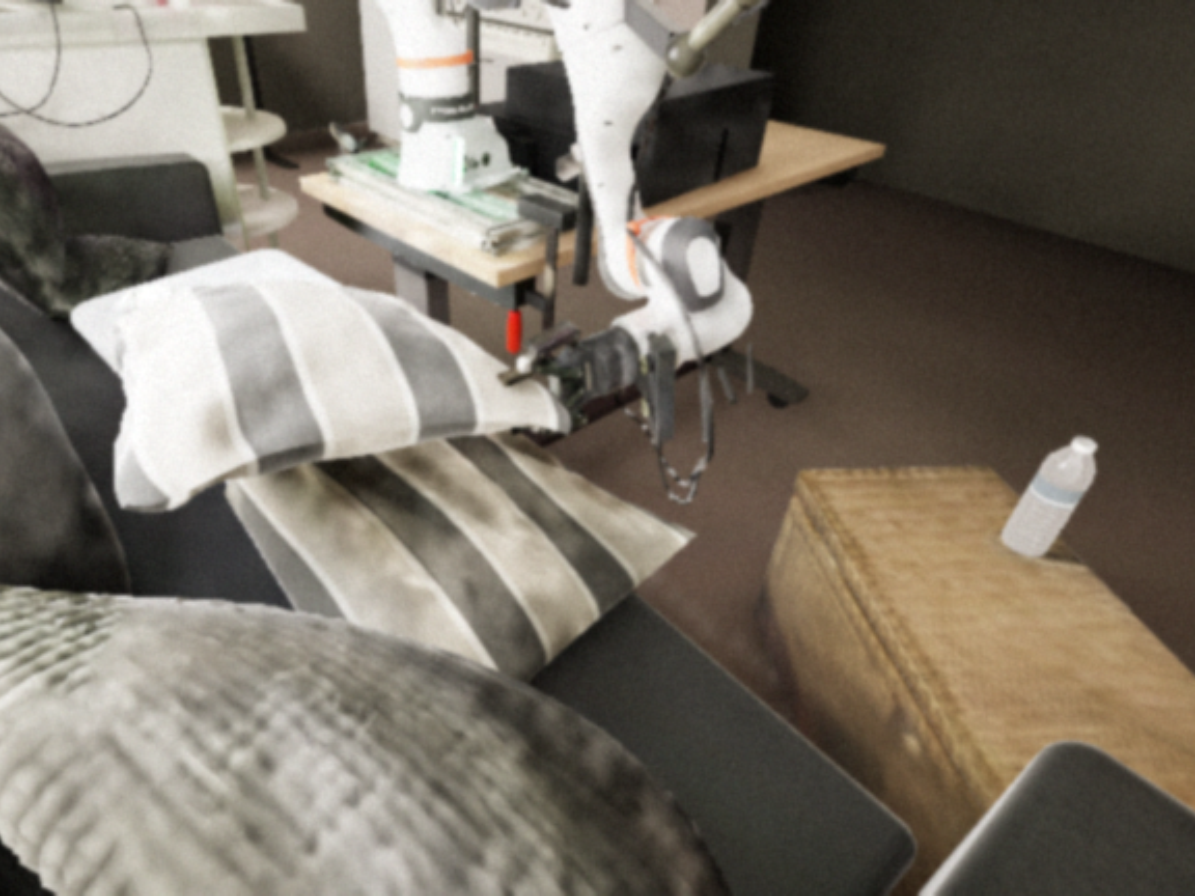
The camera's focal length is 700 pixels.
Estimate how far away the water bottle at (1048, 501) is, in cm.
104.2
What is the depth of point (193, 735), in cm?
31.3
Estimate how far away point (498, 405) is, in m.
0.77
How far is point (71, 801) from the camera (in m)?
0.28
